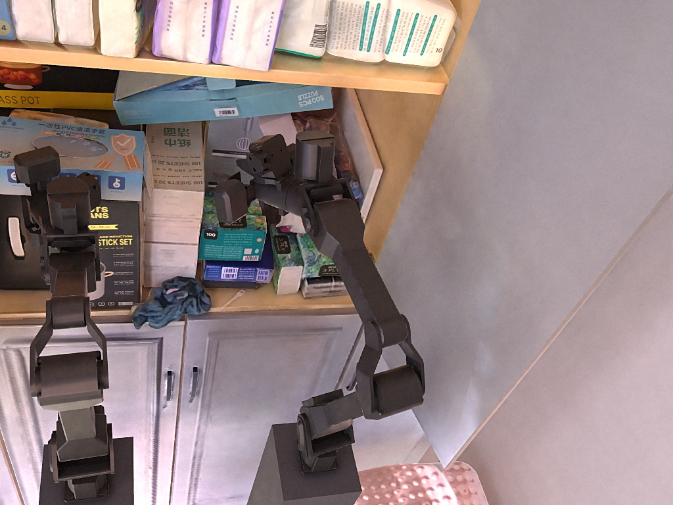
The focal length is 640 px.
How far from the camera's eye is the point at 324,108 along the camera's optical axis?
1.199 metres

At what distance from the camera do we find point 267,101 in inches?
46.06

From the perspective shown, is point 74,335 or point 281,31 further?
point 74,335

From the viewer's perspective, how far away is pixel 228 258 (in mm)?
1409

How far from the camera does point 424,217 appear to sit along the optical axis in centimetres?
121.4

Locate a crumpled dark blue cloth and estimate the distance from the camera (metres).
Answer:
(164, 300), 1.380 metres

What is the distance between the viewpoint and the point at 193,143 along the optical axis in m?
1.337

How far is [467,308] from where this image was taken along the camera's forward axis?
1145 millimetres

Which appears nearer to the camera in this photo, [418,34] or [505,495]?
[418,34]

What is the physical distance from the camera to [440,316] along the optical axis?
4.029 ft

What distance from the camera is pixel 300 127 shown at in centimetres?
157.9

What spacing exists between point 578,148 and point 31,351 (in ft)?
2.389

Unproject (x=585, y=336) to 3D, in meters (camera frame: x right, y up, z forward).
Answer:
(0.618, -0.209, 1.598)

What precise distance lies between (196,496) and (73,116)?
4.616 ft

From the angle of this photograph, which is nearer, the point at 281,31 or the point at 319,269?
the point at 281,31

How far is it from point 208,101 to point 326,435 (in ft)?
2.036

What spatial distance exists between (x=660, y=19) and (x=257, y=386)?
50.29 inches

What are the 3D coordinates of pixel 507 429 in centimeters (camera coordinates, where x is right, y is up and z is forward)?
(51.3, -53.3, 193.9)
